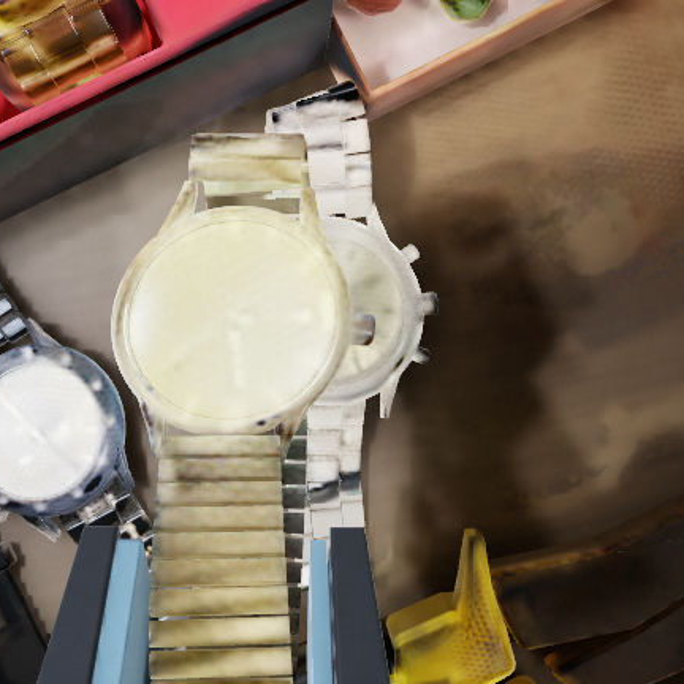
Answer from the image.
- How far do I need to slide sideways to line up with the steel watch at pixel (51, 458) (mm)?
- My estimate is 47 mm left.
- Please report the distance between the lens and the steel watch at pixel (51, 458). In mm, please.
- Roughly 197 mm.
